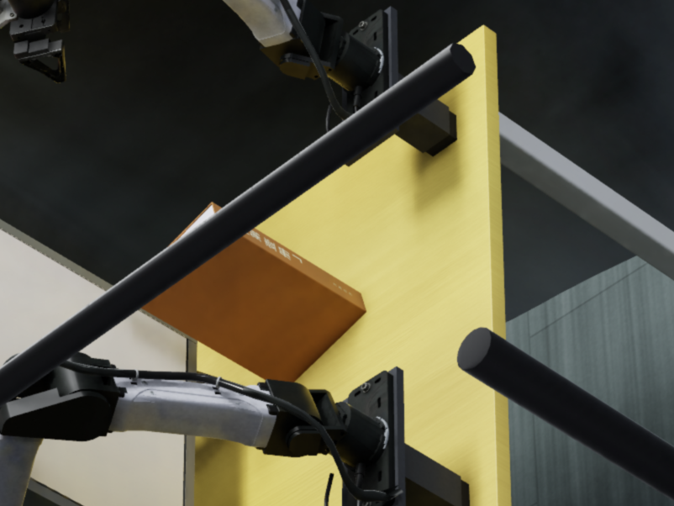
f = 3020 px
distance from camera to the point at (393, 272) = 4.01m
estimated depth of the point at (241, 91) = 4.82m
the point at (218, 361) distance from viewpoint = 4.24m
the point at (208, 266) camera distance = 3.92m
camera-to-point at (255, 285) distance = 3.95m
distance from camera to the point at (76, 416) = 3.40m
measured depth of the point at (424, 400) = 3.82m
